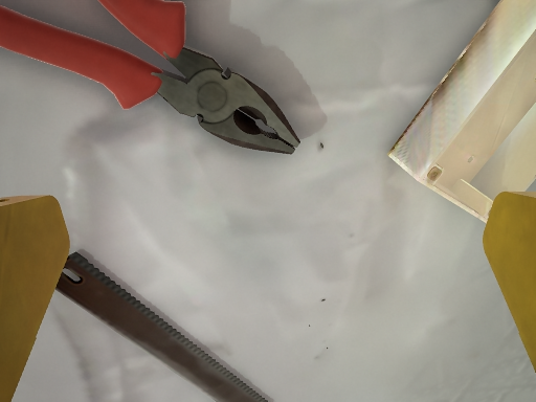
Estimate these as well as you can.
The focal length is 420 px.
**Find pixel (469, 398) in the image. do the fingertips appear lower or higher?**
higher

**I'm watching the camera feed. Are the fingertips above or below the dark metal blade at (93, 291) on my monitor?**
above

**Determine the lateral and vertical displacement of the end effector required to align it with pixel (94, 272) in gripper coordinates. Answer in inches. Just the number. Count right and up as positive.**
-4.0, -4.0

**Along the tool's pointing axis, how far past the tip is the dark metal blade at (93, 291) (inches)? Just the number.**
4.1

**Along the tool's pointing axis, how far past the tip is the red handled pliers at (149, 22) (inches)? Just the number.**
4.2

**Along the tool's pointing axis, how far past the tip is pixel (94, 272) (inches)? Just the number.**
4.2

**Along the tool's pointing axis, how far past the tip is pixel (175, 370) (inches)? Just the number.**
4.4

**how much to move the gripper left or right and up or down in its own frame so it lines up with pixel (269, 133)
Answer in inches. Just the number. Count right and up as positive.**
-0.1, -1.1

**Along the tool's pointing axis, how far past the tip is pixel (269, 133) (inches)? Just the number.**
5.1

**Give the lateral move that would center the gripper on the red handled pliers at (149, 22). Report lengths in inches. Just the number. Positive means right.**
-2.0

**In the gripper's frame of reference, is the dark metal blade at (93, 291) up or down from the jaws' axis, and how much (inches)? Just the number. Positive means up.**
-4.5

